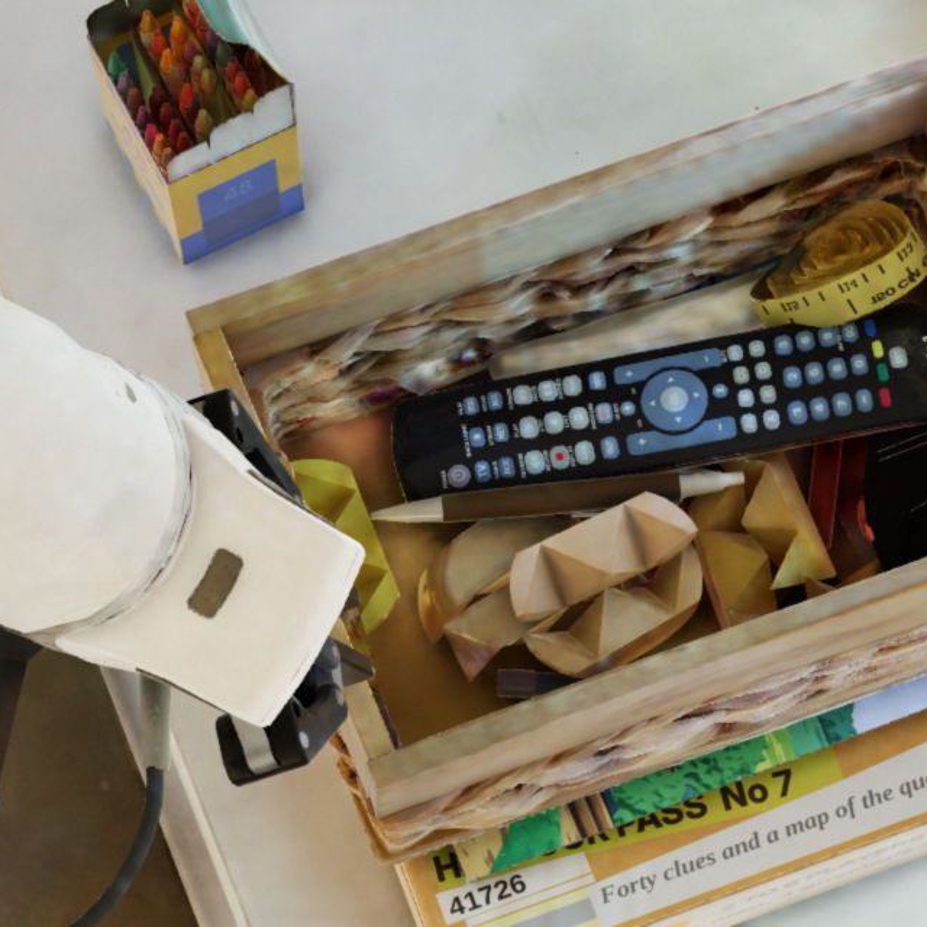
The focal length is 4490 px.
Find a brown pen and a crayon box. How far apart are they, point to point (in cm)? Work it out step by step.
Brown pen: at (572, 503), depth ~ 168.6 cm
Crayon box: at (203, 116), depth ~ 173.7 cm
Offset across the image ~ 20.6 cm
Depth offset = 173.7 - 168.6 = 5.1 cm
Straight-line distance = sqrt(offset across the image**2 + depth offset**2) = sqrt(20.6**2 + 5.1**2) = 21.2 cm
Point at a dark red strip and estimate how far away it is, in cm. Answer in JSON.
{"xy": [819, 506], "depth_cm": 170.5}
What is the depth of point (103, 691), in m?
2.907
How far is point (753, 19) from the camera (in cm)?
186.9
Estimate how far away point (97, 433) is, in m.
1.286
